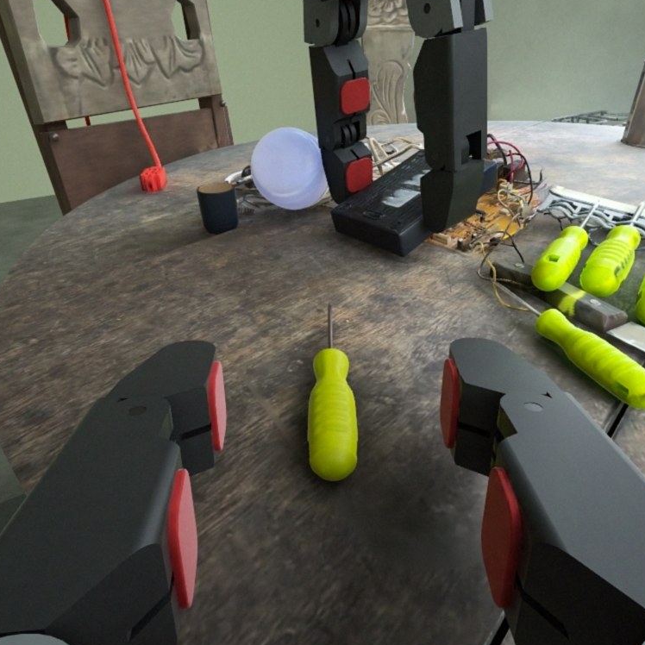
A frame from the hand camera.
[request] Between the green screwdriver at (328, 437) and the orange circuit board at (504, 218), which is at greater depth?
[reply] orange circuit board
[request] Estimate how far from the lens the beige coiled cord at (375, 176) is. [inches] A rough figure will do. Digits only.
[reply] 23
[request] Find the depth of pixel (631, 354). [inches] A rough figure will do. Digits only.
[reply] 12
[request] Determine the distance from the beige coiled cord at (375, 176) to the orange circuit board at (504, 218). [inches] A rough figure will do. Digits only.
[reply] 7
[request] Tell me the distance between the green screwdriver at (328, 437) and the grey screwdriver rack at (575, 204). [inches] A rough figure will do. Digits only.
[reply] 16
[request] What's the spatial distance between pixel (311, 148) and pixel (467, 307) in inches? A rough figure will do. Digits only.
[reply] 9
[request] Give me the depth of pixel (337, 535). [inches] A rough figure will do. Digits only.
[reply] 8
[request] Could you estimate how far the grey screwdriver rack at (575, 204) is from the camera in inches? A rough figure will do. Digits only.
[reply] 18
